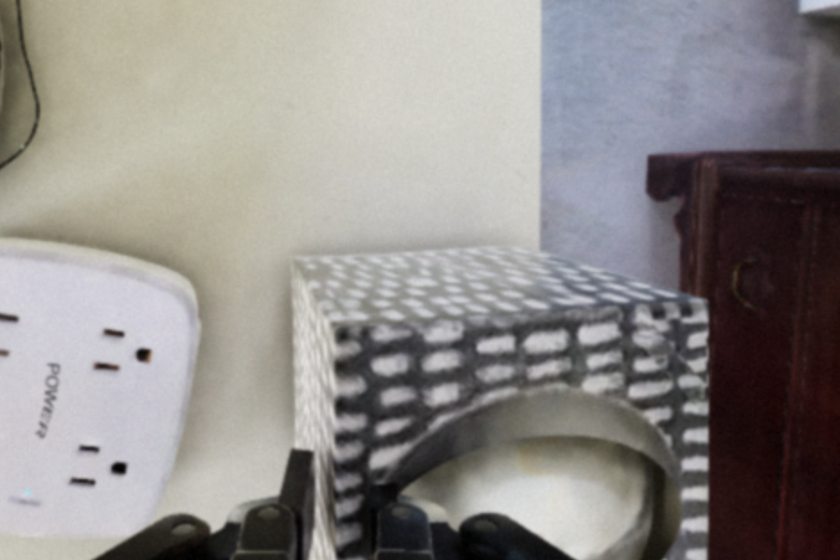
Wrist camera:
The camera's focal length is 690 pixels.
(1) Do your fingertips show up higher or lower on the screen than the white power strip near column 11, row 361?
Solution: The fingertips are lower in the picture.
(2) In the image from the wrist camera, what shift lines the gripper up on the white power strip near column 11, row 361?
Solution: Needs 4.8 inches to the left and 0.9 inches up to point at the white power strip near column 11, row 361.
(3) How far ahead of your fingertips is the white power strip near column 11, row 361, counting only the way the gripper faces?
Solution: It's 1.9 inches.
